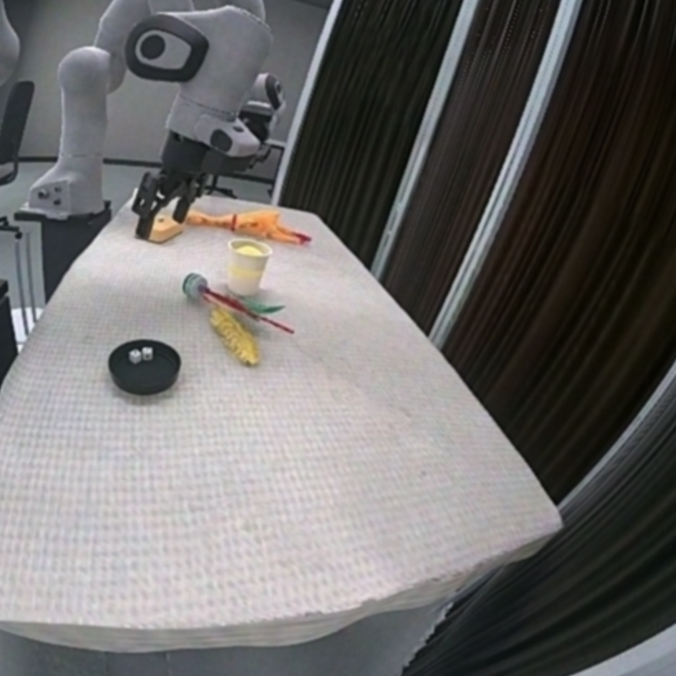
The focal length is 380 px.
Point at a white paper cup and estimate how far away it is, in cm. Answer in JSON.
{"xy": [261, 261], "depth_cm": 57.0}
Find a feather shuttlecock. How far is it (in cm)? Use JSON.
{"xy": [221, 315], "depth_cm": 51.1}
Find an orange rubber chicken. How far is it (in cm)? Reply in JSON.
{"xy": [260, 226], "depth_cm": 84.9}
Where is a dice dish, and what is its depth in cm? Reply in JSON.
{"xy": [169, 364], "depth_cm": 40.6}
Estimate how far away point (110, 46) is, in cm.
52.2
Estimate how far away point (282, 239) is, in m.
0.875
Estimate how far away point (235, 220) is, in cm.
83.9
